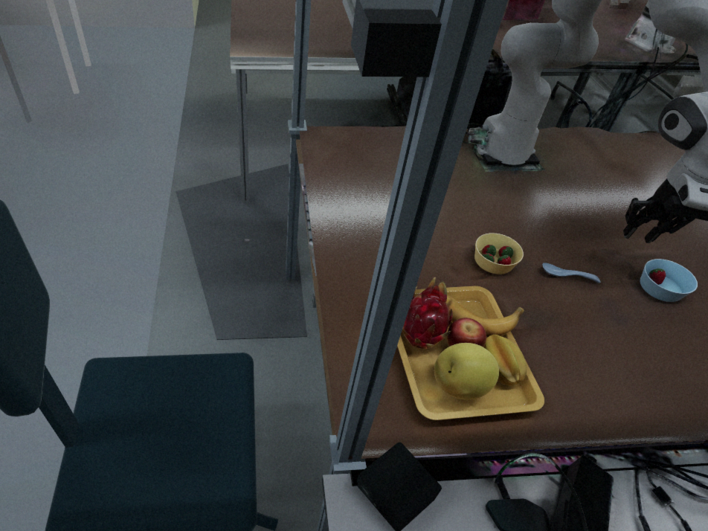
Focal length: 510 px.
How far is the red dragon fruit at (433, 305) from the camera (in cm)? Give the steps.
True size: about 15.5 cm
Edges: (420, 348), (441, 281)
Size in the image = sqrt((441 - 420)^2 + (348 - 281)^2) = 70 px
Distance = focal length * true size / size in the image = 510 * 15.5 / 70 = 112.9 cm
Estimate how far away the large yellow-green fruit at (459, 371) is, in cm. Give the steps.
True size: about 12.1 cm
Edges: (434, 371), (499, 371)
Size in the image = 499 - 434 = 65 px
Distance = focal length * true size / size in the image = 510 * 12.1 / 65 = 94.9 cm
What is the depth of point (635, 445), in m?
0.97
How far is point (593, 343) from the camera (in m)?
1.15
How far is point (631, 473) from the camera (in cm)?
95.9
